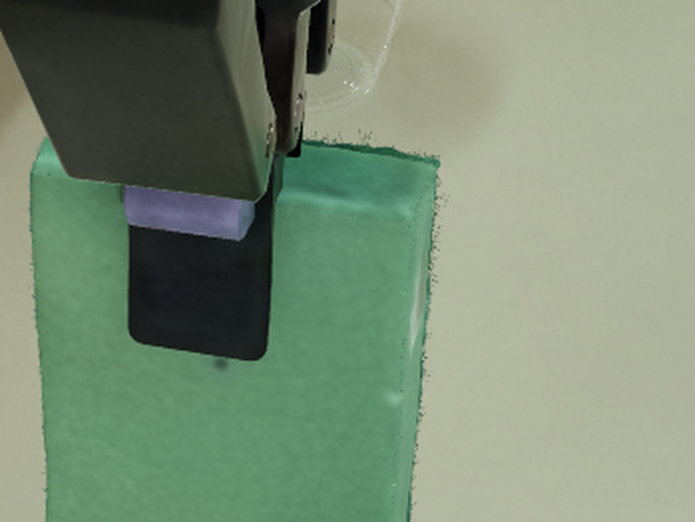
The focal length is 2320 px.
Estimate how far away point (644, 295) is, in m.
0.65
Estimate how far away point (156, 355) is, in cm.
36.3
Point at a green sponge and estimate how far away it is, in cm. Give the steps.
Position in the image: (178, 435)
Endpoints: (40, 371), (421, 388)
Span in pixels = sqrt((421 - 40)^2 + (388 - 371)^2) = 381 px
Actual span: about 6.1 cm
Distance = focal length * actual span / span in pixels = 2320 * 6.1 / 381 = 37.1 cm
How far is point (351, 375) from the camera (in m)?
0.36
